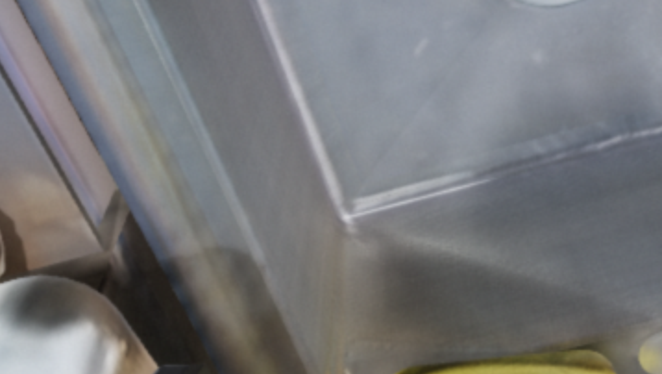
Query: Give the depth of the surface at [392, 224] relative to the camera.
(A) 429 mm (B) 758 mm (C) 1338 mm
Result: (B) 758 mm
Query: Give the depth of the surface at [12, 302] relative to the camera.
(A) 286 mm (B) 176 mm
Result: (A) 286 mm
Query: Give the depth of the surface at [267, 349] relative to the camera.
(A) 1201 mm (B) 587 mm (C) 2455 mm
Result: (B) 587 mm
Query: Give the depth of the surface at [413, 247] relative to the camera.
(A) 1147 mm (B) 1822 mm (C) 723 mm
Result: (C) 723 mm
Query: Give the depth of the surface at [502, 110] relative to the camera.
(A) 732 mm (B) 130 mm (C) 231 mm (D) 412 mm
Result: (A) 732 mm
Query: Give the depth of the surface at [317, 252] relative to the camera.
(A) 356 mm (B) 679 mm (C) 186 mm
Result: (B) 679 mm
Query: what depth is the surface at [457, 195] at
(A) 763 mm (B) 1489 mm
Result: (A) 763 mm
